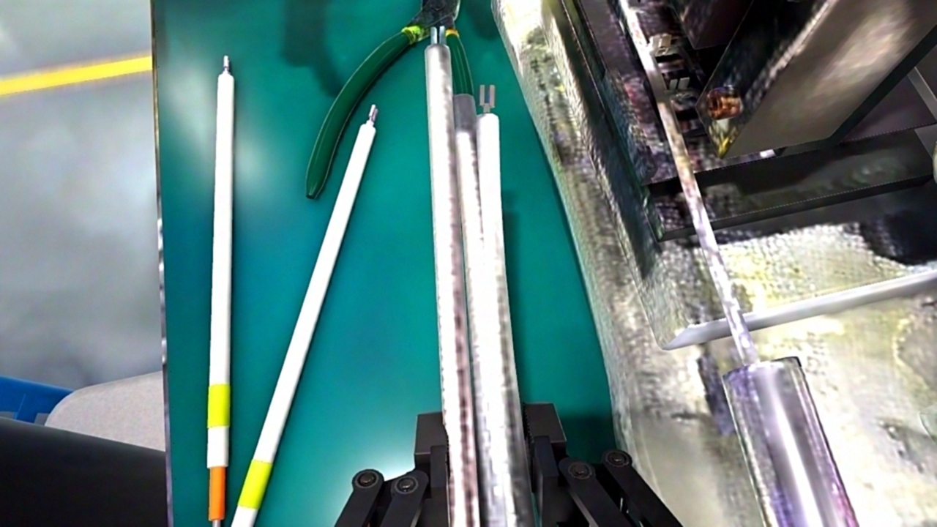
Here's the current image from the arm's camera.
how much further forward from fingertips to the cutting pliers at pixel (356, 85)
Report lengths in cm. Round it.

17 centimetres or so.

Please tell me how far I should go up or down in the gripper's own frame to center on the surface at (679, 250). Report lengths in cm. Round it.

Go 3 centimetres up.

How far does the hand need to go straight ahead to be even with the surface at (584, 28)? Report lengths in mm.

I'd say 117 millimetres.

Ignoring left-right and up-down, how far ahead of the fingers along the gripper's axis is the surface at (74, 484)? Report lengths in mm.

The surface at (74, 484) is 85 millimetres ahead.

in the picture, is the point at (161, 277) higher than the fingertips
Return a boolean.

True.

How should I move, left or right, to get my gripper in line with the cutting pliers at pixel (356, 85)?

The cutting pliers at pixel (356, 85)? left.

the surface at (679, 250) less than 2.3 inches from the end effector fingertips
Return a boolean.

false

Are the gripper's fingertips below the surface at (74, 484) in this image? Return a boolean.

False.

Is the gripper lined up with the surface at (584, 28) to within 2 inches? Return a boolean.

false

